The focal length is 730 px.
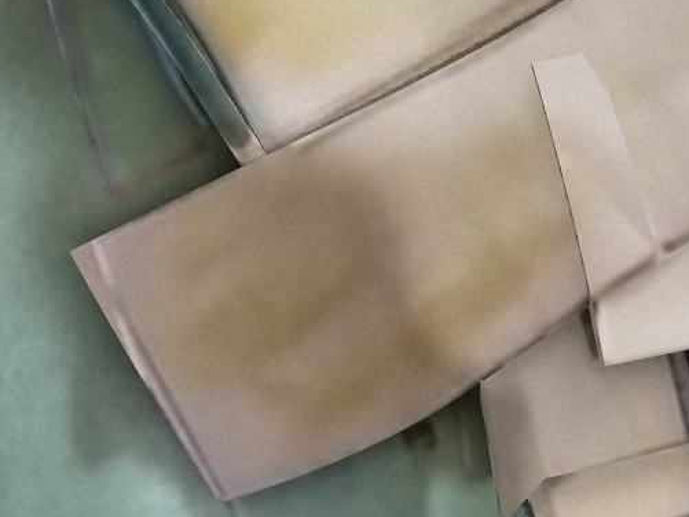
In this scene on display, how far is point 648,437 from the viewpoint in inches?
6.69

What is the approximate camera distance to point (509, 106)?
0.174 m

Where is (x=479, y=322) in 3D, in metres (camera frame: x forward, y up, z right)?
(0.177, -0.016, 0.033)

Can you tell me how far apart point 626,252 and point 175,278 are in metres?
0.114

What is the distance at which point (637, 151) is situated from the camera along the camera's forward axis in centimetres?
16.8

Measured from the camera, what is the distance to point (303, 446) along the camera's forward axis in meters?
0.183

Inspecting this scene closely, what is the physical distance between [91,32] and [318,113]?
0.074 meters

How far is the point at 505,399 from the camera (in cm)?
17.5

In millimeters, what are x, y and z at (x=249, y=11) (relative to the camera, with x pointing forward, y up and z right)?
(196, 69, -27)

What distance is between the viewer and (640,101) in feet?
0.552

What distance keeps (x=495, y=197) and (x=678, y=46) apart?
0.062 meters

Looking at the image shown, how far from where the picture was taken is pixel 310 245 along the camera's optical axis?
18.5 cm

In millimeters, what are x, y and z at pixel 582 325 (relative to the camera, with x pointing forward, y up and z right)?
(178, -17, 60)

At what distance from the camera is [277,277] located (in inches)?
7.29

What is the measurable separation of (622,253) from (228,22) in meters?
0.123

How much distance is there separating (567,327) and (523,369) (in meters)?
0.016

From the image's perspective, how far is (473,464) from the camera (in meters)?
0.195
